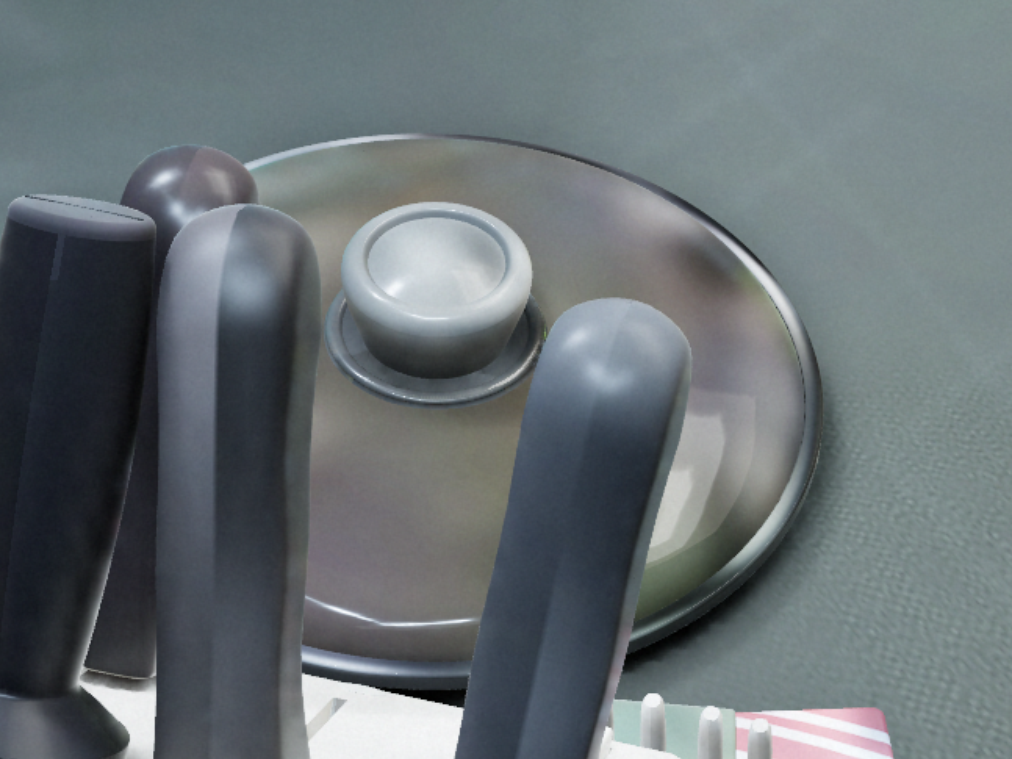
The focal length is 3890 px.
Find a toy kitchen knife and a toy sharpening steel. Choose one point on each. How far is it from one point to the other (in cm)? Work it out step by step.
Toy kitchen knife: pixel (240, 640), depth ≈ 36.0 cm
Toy sharpening steel: pixel (71, 376), depth ≈ 35.8 cm
Offset in the image plane ≈ 2.9 cm
Depth offset = 36.0 − 35.8 = 0.2 cm
Straight-line distance = √(offset in the image plane² + depth offset²) = √(2.9² + 0.2²) = 2.9 cm
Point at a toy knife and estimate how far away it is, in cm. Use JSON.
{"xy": [571, 600], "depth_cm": 34.9}
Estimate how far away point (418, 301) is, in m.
0.565
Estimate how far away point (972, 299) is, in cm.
61.5
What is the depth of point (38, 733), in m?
0.362
